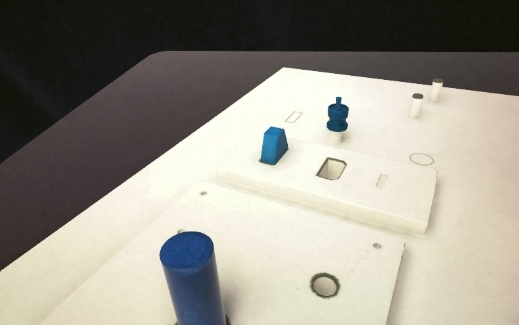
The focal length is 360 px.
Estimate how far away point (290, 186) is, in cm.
19.5
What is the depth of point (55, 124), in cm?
30.7
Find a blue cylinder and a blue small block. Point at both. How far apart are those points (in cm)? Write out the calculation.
Blue cylinder: at (197, 277), depth ~ 10.0 cm
Blue small block: at (272, 147), depth ~ 21.1 cm
Gap in the image plane ~ 4.7 cm
Depth gap = 21.1 - 10.0 = 11.1 cm
Straight-line distance = sqrt(gap in the image plane**2 + depth gap**2) = sqrt(4.7**2 + 11.1**2) = 12.1 cm
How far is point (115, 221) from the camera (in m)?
0.19
